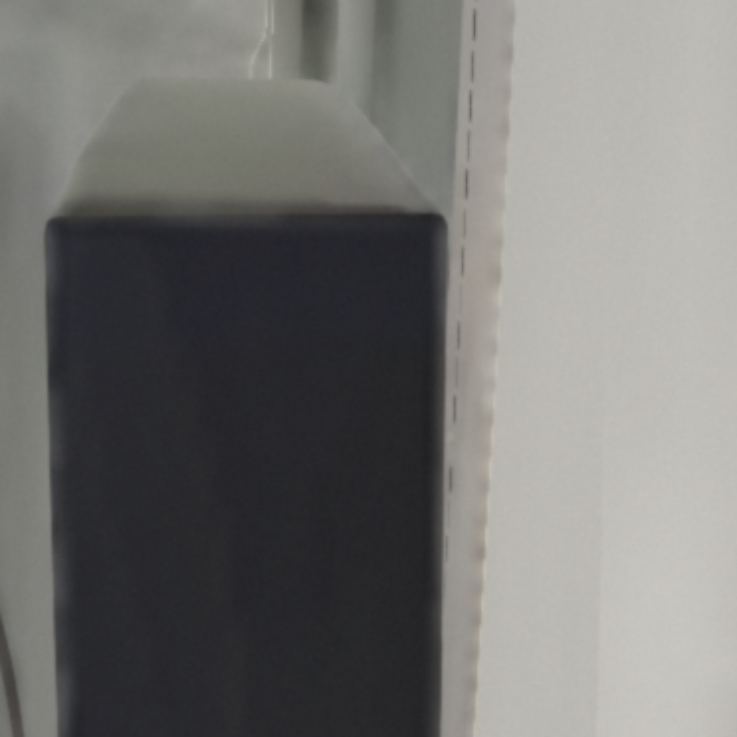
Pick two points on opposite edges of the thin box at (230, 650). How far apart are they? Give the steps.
True size ≈ 2.0 cm
Edges: (53, 650), (441, 650)
Size in pixels = 441 - 53 = 388 px
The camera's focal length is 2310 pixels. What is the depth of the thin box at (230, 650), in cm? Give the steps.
Depth = focal length * true size / size in pixels = 2310 * 2.0 / 388 = 11.9 cm
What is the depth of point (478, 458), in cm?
31.3
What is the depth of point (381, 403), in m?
0.12
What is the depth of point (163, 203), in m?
0.12
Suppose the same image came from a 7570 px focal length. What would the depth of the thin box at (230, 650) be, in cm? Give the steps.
Depth = focal length * true size / size in pixels = 7570 * 2.0 / 388 = 39.0 cm
